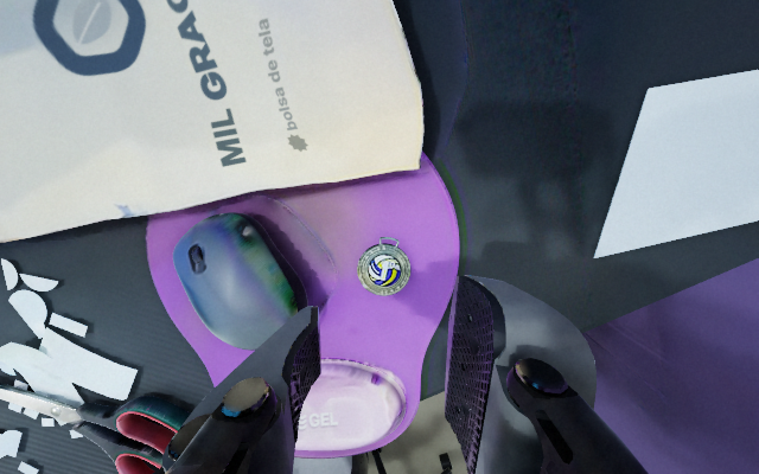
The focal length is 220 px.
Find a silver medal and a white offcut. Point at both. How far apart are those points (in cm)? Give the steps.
Silver medal: at (378, 268), depth ≈ 15.0 cm
White offcut: at (684, 148), depth ≈ 14.4 cm
Gap in the image plane ≈ 21.2 cm
Depth gap = 15.0 − 14.4 = 0.6 cm
Straight-line distance = √(gap in the image plane² + depth gap²) = √(21.2² + 0.6²) = 21.2 cm
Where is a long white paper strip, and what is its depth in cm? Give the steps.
Location: (69, 363)
Opposite edges: (40, 346), (130, 388)
Span in the image = √((130 − 40)² + (388 − 346)²) = 99 px
Physical span ≈ 6.7 cm
Distance from the camera = focal length × physical span ÷ span in the image = 220 × 6.7 ÷ 99 = 14.9 cm
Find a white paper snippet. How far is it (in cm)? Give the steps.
Location: (31, 301)
Opposite edges: (17, 290), (43, 322)
Span in the image = √((43 − 17)² + (322 − 290)²) = 41 px
Physical span ≈ 2.7 cm
Distance from the camera = focal length × physical span ÷ span in the image = 220 × 2.7 ÷ 41 = 14.5 cm
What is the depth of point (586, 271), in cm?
15.6
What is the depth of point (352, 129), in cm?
12.0
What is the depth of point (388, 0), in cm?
10.3
